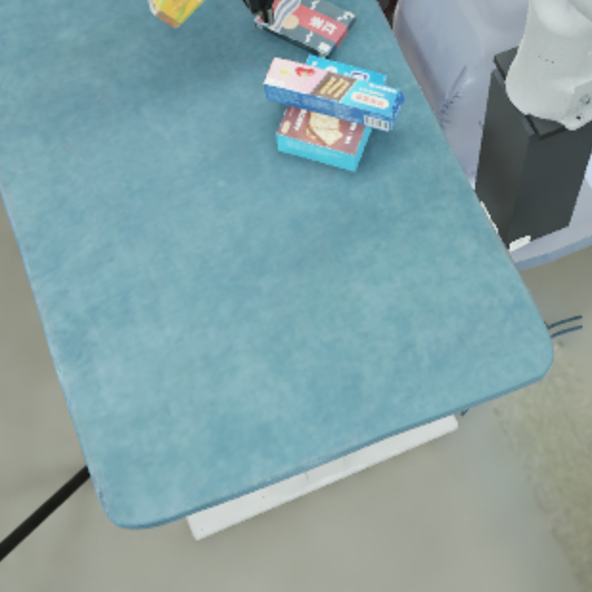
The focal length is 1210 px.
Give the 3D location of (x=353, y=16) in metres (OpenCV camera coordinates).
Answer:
(0.098, -0.476, 2.039)

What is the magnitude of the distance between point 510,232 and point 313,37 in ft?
1.810

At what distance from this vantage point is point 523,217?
223.5cm

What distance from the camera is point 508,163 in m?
2.110

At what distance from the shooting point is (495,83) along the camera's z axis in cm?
201.3

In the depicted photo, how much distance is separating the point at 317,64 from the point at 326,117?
10.4 centimetres

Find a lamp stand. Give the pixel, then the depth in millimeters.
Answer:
(0,550), 2220 millimeters

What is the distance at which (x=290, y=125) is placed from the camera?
1.919 meters

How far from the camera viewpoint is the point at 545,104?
6.281ft

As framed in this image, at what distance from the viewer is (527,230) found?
230.0cm

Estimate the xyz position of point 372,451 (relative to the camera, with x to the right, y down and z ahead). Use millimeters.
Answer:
(161, 325, 2537)

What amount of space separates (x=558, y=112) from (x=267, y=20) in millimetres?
570

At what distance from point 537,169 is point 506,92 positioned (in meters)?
0.163

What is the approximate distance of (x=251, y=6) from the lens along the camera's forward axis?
1.532m

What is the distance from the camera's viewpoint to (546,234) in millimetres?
2355

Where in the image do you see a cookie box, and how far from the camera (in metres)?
(315,135), 1.909 metres
